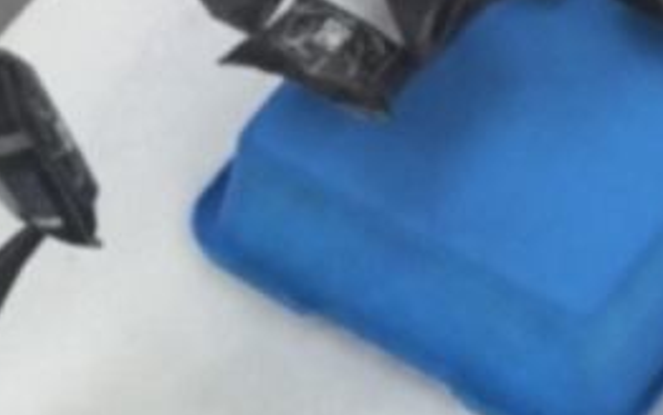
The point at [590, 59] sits 1.6 meters from the camera.
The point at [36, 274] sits 1.6 meters from the camera.
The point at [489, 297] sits 1.5 meters from the camera.
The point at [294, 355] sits 1.6 meters from the camera.
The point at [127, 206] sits 1.6 meters from the camera.
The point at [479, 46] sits 1.6 meters from the camera.
